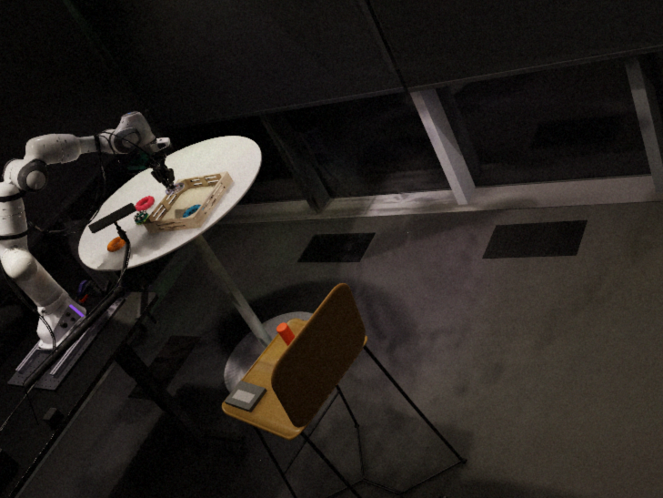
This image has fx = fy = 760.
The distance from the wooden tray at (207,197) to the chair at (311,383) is 1.04 meters.
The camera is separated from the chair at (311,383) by 2.35 meters.
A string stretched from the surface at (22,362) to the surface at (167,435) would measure 0.97 meters.
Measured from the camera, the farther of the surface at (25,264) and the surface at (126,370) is the surface at (126,370).
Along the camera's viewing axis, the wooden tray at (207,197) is 3.06 meters out.
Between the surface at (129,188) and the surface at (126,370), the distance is 0.89 meters.
